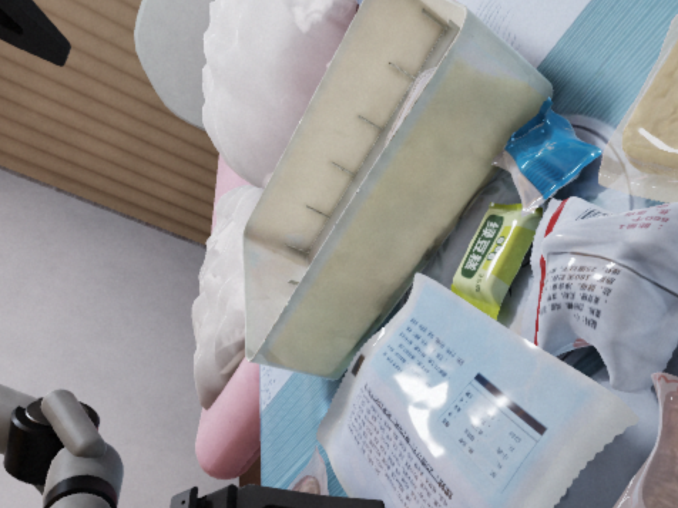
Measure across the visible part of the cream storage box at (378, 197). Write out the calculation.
True size ≈ 30.7 cm
Endpoints: (287, 371), (475, 14)
Size in pixels = √((475 − 287)² + (371 − 14)²) = 403 px
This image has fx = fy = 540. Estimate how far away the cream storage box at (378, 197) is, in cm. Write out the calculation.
Distance from the camera = focal length × true size ÷ size in pixels = 540 × 30.7 ÷ 403 = 41.1 cm
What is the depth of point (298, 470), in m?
0.529
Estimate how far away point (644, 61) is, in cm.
31.0
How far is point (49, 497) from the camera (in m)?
0.479
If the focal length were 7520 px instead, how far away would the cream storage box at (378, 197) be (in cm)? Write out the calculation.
Distance from the camera = focal length × true size ÷ size in pixels = 7520 × 30.7 ÷ 403 = 572.9 cm
